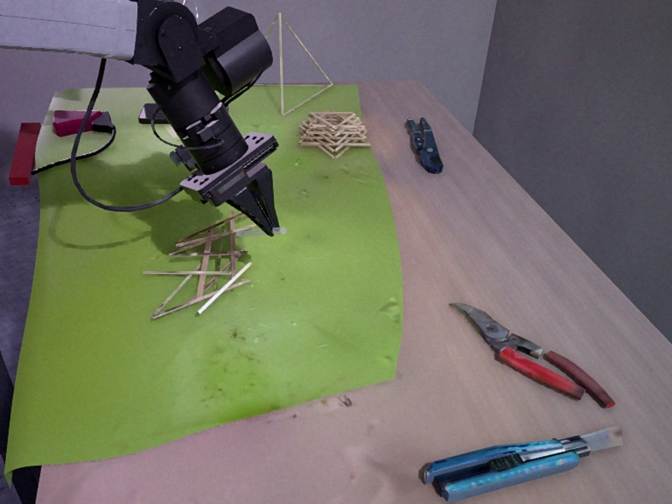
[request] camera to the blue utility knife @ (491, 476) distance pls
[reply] The depth is 539 mm.
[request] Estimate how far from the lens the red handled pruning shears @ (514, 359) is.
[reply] About 666 mm.
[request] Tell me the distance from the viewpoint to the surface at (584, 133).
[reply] Close to 1799 mm.
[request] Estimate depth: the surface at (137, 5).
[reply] 518 mm from the camera.
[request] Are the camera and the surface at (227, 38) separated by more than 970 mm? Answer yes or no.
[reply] No
